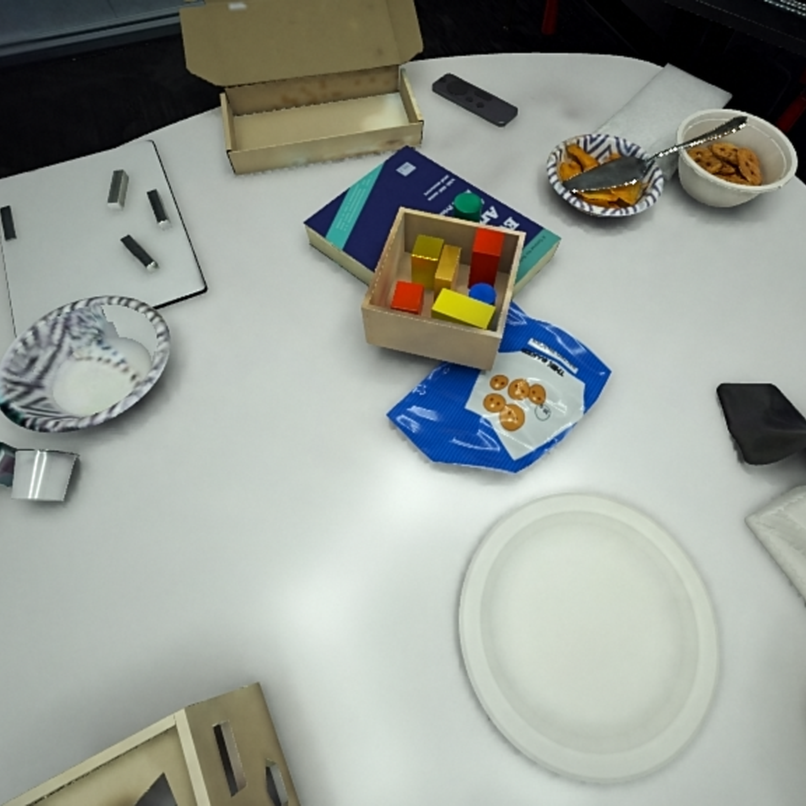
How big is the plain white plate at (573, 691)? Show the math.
Physical size ≈ 22.0 cm
Edges: (476, 693), (702, 581)
Size in the image = sqrt((702 - 476)^2 + (693 - 581)^2) = 252 px
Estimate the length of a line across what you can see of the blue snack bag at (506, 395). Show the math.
Physical size ≈ 19.7 cm
Edges: (435, 461), (572, 335)
Size in the image = sqrt((572 - 435)^2 + (461 - 335)^2) = 186 px
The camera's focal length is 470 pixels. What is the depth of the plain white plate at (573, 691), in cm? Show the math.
Depth = focal length * physical size / size in the image = 470 * 22.0 / 252 = 41.0 cm
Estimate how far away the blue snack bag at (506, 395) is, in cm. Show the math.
Depth = focal length * physical size / size in the image = 470 * 19.7 / 186 = 49.8 cm
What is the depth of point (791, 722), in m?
0.391
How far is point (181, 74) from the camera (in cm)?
194.4
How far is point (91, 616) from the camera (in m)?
0.408
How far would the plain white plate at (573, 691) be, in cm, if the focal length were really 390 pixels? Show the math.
Depth = focal length * physical size / size in the image = 390 * 22.0 / 252 = 34.0 cm
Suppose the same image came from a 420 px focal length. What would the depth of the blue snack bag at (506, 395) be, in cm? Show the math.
Depth = focal length * physical size / size in the image = 420 * 19.7 / 186 = 44.5 cm
